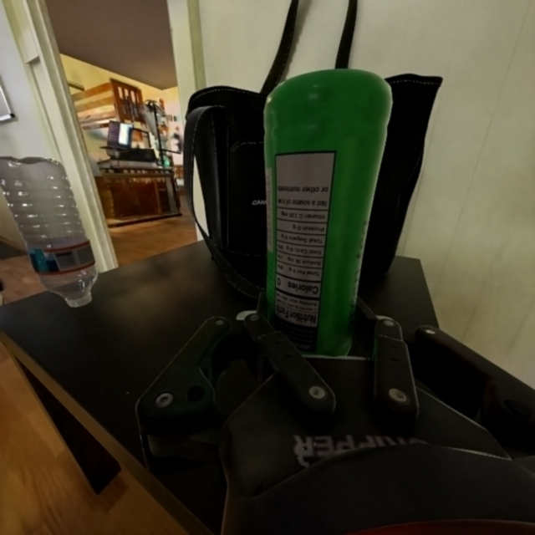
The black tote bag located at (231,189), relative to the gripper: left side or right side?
Left
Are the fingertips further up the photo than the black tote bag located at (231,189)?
No
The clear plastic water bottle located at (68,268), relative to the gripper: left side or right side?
Left
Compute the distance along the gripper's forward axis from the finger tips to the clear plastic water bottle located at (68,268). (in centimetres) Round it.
About 10 cm
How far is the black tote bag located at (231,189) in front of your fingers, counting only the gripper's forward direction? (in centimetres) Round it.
About 26 cm
